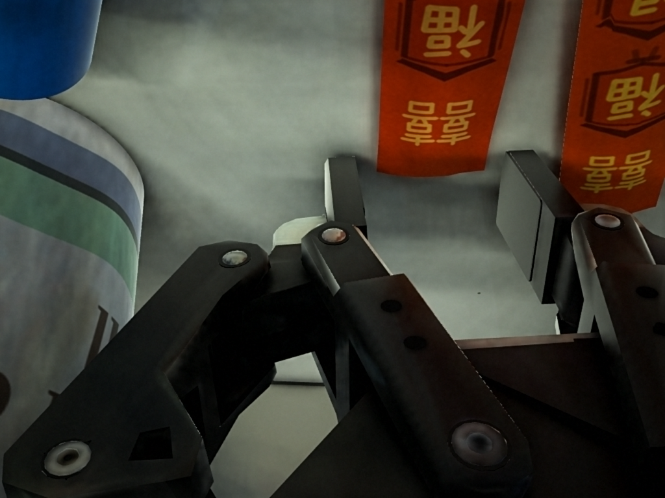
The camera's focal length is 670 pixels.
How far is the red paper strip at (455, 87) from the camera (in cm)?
14.3
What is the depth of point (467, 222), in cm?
18.9
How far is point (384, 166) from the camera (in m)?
0.165
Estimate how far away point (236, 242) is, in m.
0.124
